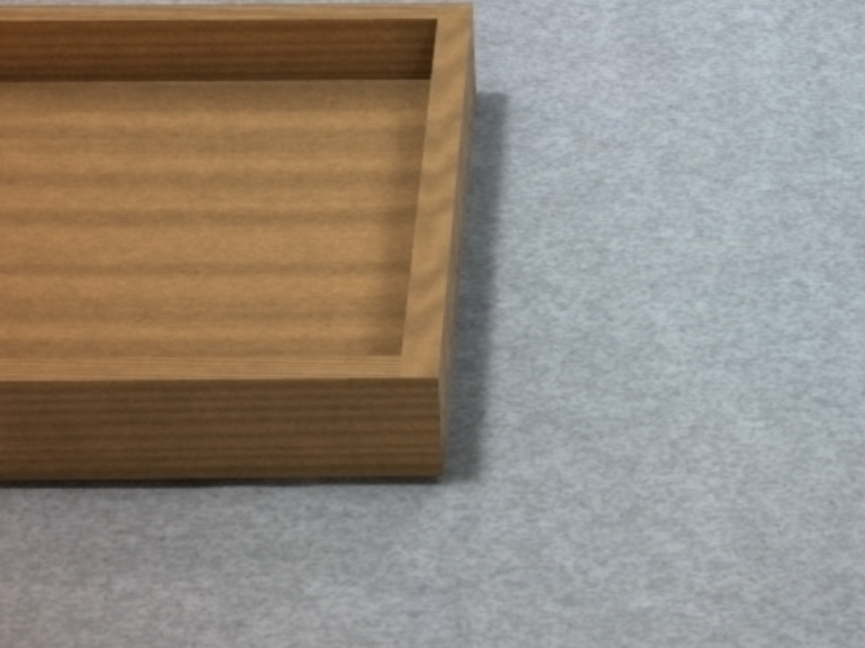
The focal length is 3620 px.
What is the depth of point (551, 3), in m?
0.936
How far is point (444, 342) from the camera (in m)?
0.763
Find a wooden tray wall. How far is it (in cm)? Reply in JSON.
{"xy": [60, 44], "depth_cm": 87.3}
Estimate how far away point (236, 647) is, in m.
0.711
